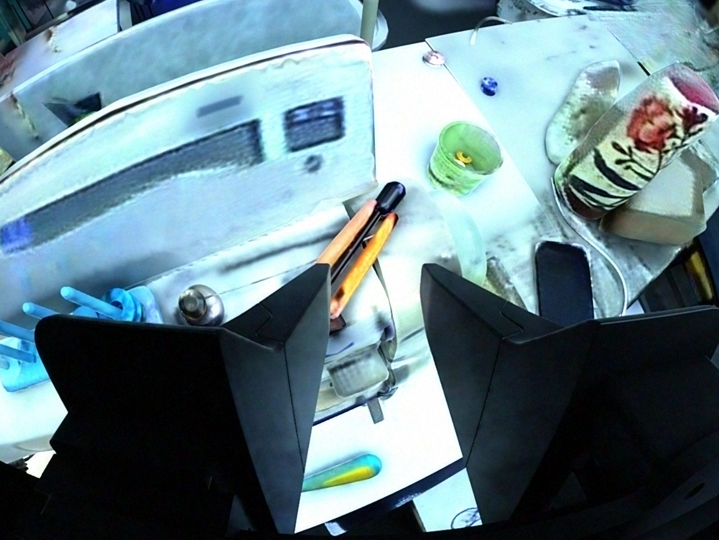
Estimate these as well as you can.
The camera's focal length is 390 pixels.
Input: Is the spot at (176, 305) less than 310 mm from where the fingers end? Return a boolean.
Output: True
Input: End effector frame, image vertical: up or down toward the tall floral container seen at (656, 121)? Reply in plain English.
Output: In this camera frame, the fingers aim at the tall floral container seen at (656, 121) once they move up.
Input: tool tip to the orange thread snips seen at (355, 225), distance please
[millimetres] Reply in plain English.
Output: From the end effector fingertips to the orange thread snips seen at (355, 225) it is 93 mm.
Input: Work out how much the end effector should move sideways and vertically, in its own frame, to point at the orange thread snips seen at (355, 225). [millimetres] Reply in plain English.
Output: The alignment correction needed for the orange thread snips seen at (355, 225) in the tool frame is 6 mm to the left and 16 mm down.
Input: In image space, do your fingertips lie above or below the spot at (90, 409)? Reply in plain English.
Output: In the camera image, the fingertips are above the spot at (90, 409).
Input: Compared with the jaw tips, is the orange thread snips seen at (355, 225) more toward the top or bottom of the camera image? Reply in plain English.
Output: The orange thread snips seen at (355, 225) is nearer the top of the camera image than the jaw tips.
